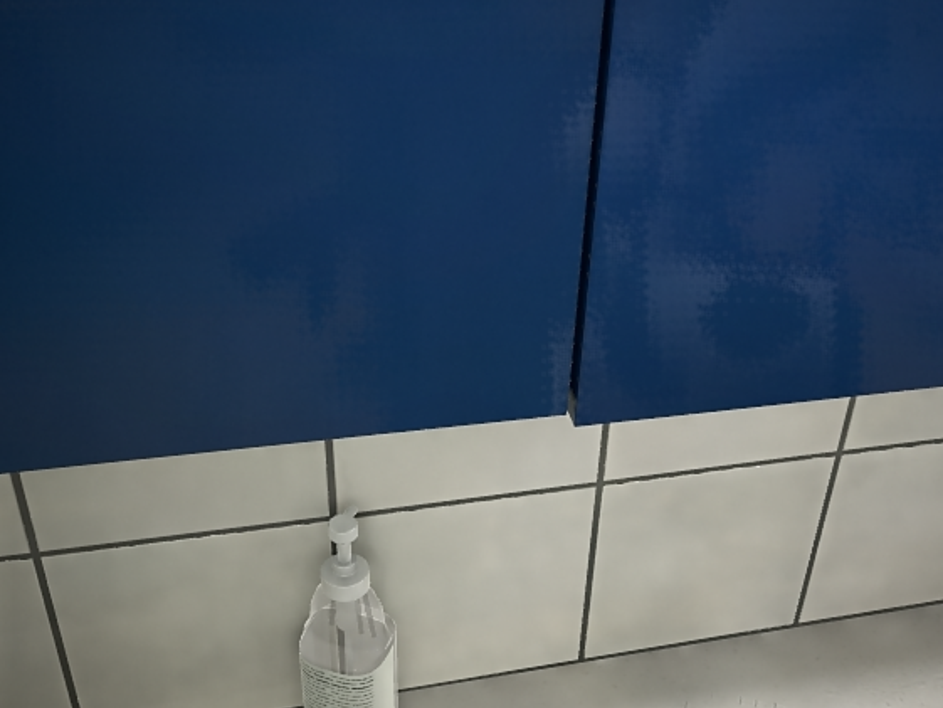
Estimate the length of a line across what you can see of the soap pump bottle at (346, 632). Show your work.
True size ≈ 6.9 cm
Opposite edges: (302, 633), (396, 631)
Apparent size = √((396 - 302)² + (633 - 631)²) = 94 px
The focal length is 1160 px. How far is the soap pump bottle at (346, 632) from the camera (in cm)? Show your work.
Distance = focal length · true size / apparent size = 1160 · 6.9 / 94 = 85.1 cm
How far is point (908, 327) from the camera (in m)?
0.362
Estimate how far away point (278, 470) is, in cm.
80.3
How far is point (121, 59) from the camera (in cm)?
26.0
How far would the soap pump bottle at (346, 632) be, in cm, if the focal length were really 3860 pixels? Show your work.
Distance = focal length · true size / apparent size = 3860 · 6.9 / 94 = 283.3 cm
